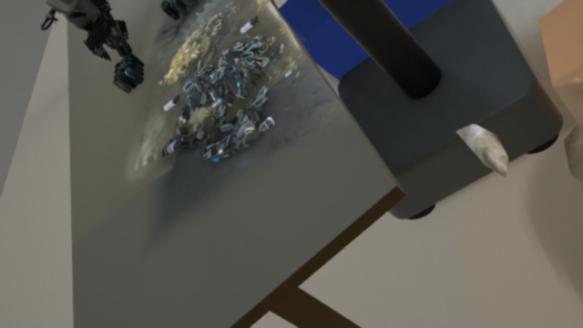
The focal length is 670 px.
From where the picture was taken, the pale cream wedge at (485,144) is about 4.8 feet away.
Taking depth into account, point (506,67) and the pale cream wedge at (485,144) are 1.7 feet apart.
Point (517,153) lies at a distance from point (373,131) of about 1.4 feet.
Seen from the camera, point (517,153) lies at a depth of 6.3 feet.
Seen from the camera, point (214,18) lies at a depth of 5.9 feet.
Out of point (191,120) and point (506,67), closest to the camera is point (191,120).
